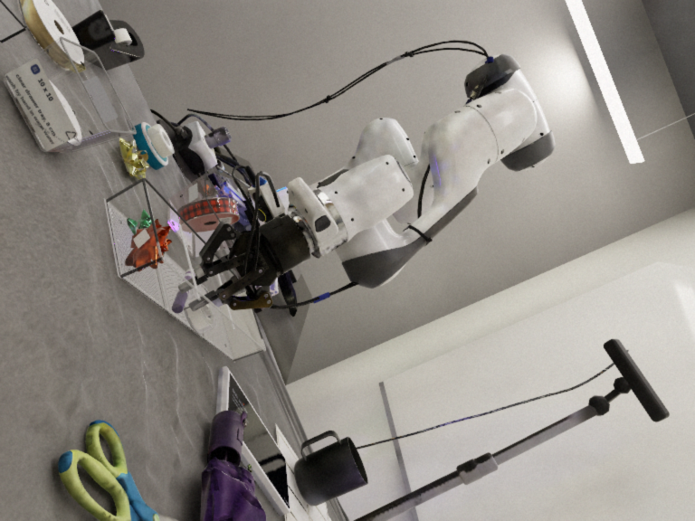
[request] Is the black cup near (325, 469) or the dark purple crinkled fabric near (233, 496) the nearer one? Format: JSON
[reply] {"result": "dark purple crinkled fabric"}
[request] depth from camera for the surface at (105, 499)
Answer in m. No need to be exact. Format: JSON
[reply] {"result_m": 0.45}
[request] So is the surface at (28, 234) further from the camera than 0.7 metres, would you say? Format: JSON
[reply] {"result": false}
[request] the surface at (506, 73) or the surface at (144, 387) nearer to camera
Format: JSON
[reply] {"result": "surface at (144, 387)"}
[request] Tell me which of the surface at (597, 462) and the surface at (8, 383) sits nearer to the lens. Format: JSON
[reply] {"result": "surface at (8, 383)"}
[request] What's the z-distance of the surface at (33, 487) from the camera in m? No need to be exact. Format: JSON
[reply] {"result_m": 0.38}
